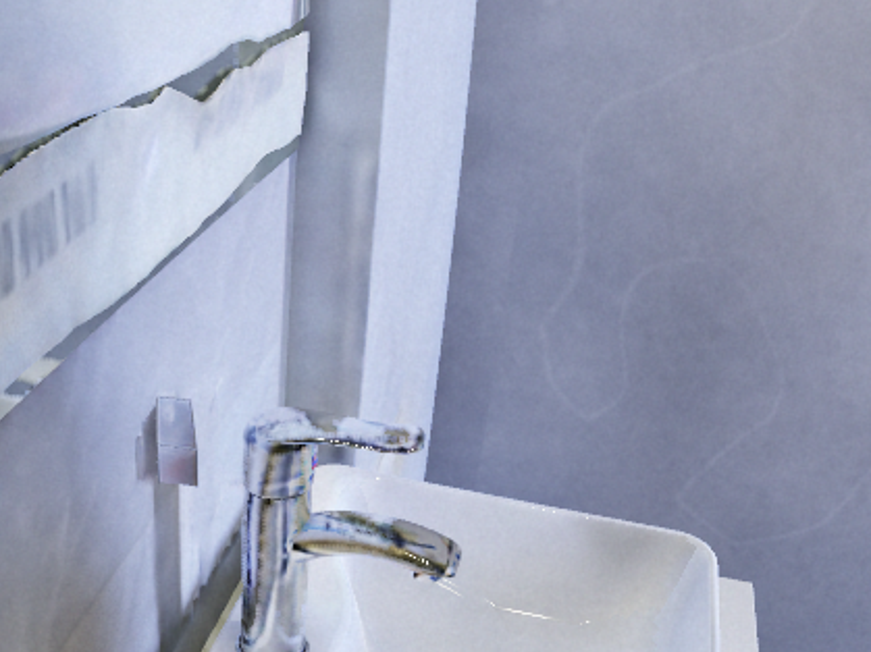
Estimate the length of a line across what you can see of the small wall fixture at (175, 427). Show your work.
Actual span ≈ 5.3 cm
Edge pixels: (174, 396), (178, 483)
Apparent span = √((178 - 174)² + (483 - 396)²) = 87 px
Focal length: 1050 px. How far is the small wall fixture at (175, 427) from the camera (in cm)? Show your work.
Distance from the camera = focal length · actual span / apparent span = 1050 · 5.3 / 87 = 64.0 cm
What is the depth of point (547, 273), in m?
1.334
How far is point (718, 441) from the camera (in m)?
1.371
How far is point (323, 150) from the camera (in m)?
0.808
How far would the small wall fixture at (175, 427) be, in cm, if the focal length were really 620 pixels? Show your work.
Distance from the camera = focal length · actual span / apparent span = 620 · 5.3 / 87 = 37.8 cm
